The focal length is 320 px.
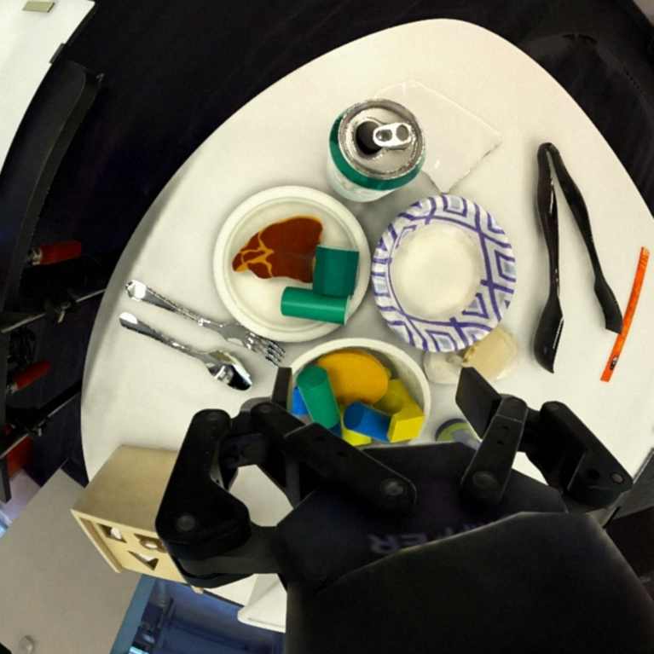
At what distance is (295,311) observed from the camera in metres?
0.292

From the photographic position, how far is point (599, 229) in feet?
0.978

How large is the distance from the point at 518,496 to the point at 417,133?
19.7 cm

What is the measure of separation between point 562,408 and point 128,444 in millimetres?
493

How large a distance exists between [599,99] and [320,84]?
1591mm

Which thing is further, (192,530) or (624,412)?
(624,412)

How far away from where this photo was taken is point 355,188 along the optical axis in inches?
8.25

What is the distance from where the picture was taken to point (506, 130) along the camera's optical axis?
0.877 ft

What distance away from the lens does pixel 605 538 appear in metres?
0.032

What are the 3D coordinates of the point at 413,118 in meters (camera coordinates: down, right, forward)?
(-0.130, 0.054, 0.166)

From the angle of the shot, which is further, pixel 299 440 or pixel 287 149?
pixel 287 149

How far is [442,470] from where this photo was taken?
0.083 metres

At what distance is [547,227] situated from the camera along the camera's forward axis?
10.98 inches

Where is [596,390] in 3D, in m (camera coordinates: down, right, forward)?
(0.099, 0.422, 0.370)

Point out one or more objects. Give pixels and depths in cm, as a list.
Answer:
- green soda can (369,159): 17.7 cm
- toy steak (282,239): 28.8 cm
- blue cylinder (361,421): 28.7 cm
- patterned paper bowl (445,249): 30.5 cm
- dark green prism block (338,269): 27.1 cm

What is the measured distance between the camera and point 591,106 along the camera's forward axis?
82.9cm

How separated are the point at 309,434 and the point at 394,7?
4.644 feet

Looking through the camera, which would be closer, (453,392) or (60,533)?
(453,392)
